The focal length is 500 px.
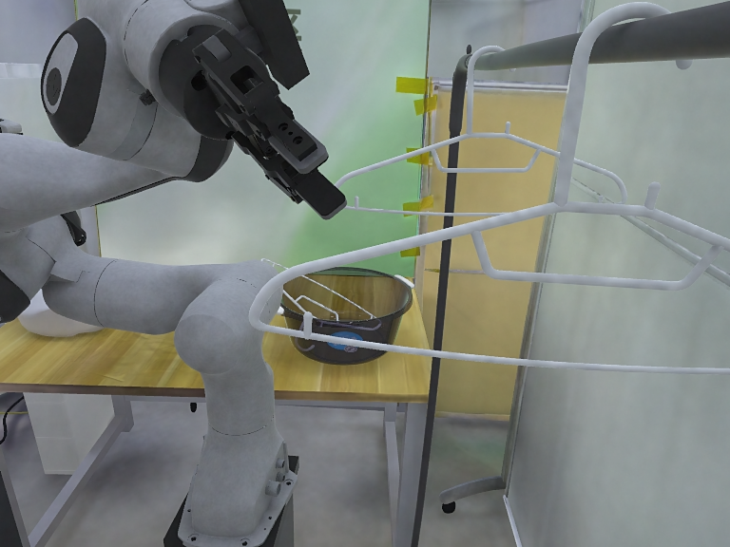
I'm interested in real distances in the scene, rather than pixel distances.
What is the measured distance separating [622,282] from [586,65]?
12.3 centimetres

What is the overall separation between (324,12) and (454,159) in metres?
1.008

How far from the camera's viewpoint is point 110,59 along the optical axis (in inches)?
16.63

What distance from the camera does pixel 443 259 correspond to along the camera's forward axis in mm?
1016

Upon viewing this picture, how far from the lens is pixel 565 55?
0.322 meters

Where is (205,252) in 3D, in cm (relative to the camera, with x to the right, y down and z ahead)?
(-58.1, -7.8, 183.8)

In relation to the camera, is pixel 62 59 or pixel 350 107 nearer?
pixel 62 59

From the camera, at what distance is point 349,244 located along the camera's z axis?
1.842 m

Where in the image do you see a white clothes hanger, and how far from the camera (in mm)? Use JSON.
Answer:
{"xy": [469, 123], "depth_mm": 617}

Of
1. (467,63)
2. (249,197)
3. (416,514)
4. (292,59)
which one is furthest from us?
(249,197)

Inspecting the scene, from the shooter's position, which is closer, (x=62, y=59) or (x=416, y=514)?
(x=62, y=59)

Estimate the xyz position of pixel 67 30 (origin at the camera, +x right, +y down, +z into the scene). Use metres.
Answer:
(-0.254, -0.207, 0.430)

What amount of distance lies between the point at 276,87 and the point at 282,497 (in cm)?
74.1

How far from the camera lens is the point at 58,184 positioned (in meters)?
0.587

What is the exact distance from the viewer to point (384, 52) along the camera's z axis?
66.51 inches

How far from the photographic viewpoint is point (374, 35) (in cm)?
167.6

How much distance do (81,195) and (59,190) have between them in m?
0.023

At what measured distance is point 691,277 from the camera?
0.953 feet
